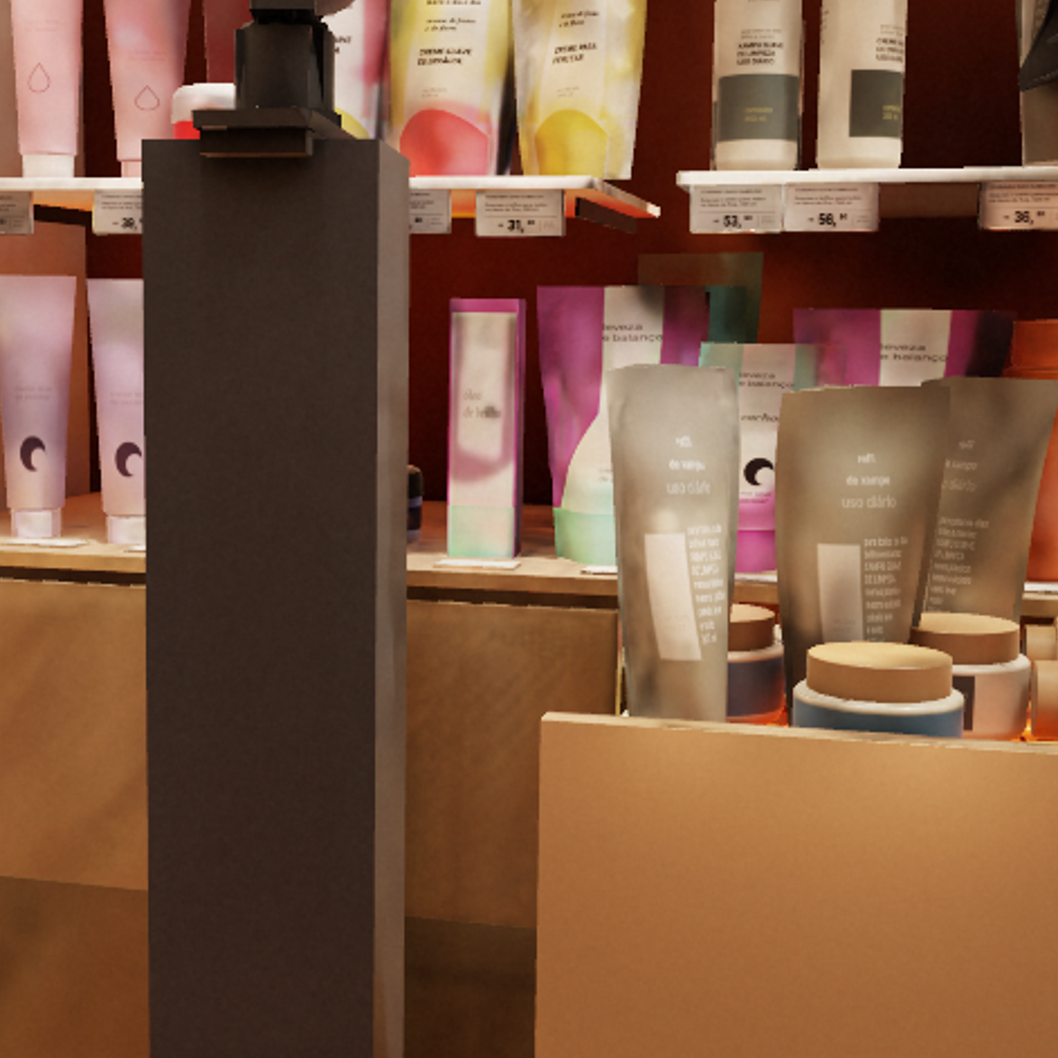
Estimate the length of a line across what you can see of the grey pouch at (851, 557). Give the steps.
True size ~ 9.7 cm
Endpoints: (775, 557), (932, 557)
Apparent size = 932 - 775 = 157 px
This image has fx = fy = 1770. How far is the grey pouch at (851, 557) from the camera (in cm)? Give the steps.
Depth = focal length * true size / apparent size = 1770 * 9.7 / 157 = 109.4 cm
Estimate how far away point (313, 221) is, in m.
1.023
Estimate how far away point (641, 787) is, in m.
0.934
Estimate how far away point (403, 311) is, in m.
1.133
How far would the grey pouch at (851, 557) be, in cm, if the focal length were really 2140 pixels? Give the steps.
Depth = focal length * true size / apparent size = 2140 * 9.7 / 157 = 132.2 cm
